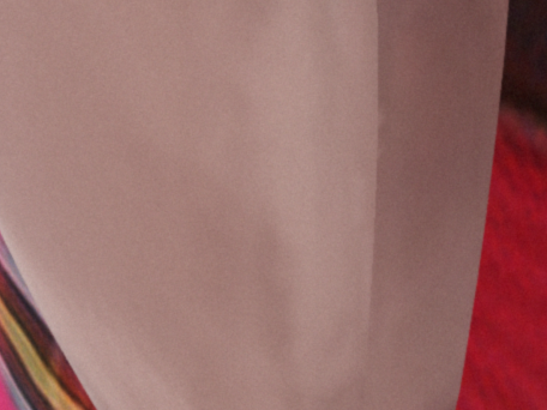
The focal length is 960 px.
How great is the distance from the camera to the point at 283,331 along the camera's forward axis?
4.3 cm

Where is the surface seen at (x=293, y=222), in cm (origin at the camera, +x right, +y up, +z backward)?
(0.1, -0.1, -3.9)

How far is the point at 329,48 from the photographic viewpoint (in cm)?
3.5

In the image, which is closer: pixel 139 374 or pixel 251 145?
pixel 251 145

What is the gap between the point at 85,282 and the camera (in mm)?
65

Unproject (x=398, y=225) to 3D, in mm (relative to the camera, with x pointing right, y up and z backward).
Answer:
(5, -1, -41)

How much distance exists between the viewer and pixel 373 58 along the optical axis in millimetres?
36

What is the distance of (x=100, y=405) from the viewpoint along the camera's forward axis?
0.09m

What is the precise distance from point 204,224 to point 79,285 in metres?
0.03

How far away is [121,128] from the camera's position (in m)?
0.05

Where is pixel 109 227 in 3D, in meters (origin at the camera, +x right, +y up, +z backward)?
(-0.009, -0.001, -0.055)

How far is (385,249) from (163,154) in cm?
1.1

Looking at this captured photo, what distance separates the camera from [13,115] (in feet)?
0.21

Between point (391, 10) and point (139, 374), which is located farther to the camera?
point (139, 374)

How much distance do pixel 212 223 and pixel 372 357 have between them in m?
0.01

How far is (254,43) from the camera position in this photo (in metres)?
0.04

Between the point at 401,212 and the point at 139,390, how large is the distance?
0.103 feet

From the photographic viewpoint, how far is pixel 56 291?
0.07 meters

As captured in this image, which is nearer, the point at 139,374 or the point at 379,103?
the point at 379,103
